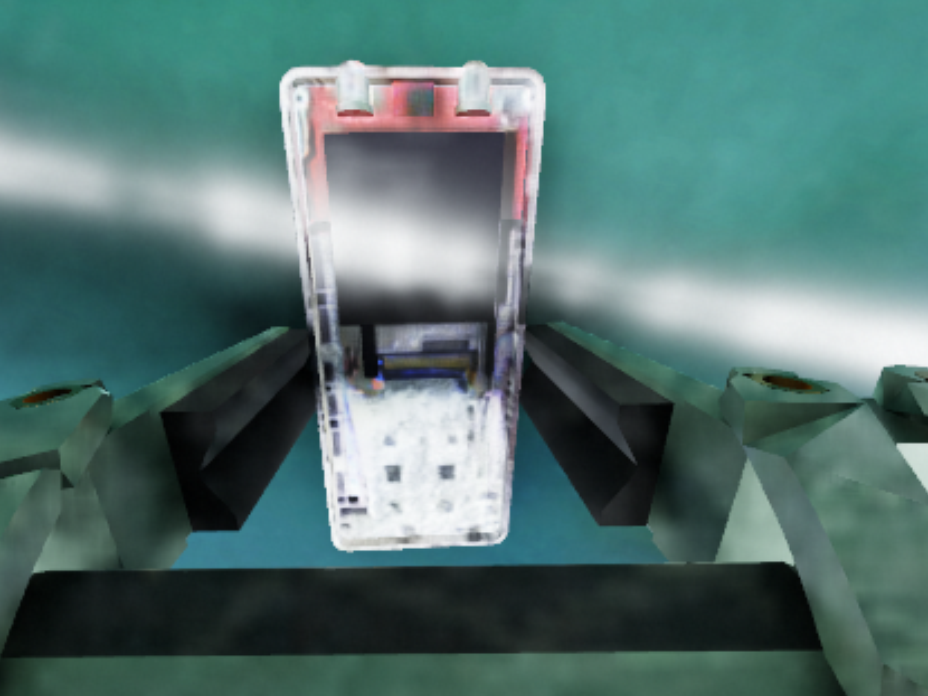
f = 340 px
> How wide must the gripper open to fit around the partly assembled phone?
roughly 2.3 inches
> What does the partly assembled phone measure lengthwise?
roughly 5.3 inches
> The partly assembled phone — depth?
roughly 4.0 inches
